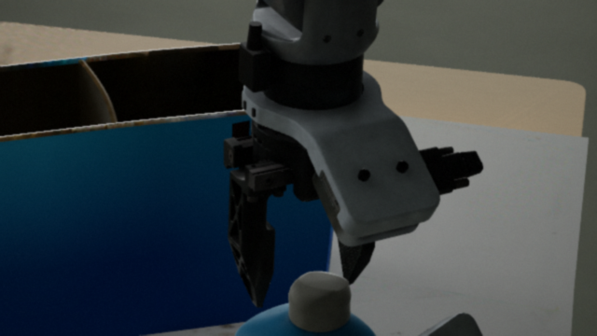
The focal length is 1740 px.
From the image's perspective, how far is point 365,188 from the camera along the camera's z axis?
78.5 centimetres

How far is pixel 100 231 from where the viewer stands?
1.145 meters

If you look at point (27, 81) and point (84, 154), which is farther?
point (27, 81)

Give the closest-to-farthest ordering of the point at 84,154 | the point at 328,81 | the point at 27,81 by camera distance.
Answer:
the point at 328,81 → the point at 84,154 → the point at 27,81

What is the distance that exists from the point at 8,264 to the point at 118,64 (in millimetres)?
165

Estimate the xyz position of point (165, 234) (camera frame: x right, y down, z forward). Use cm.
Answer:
(-8.9, 4.4, 116.0)

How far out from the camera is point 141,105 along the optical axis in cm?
122.5

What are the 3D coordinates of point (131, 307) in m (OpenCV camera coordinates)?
(-0.113, 0.094, 1.178)

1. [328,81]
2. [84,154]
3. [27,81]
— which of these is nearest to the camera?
[328,81]

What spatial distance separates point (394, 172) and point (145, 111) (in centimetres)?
46.2

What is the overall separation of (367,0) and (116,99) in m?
0.451

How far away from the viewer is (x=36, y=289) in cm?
115.1

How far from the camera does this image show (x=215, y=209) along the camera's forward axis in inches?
45.74

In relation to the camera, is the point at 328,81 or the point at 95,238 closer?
the point at 328,81

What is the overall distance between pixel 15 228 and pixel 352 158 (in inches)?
15.58

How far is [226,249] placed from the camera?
1178 millimetres

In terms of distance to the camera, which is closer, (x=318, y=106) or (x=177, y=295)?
(x=318, y=106)

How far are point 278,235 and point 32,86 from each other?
197mm

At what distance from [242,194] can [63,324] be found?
36.5 centimetres

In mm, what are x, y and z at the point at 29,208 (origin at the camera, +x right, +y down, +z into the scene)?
(-173, 26, 1123)

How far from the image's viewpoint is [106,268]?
1159 mm

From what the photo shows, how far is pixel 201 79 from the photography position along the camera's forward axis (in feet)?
4.034

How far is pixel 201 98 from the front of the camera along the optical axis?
1235 mm
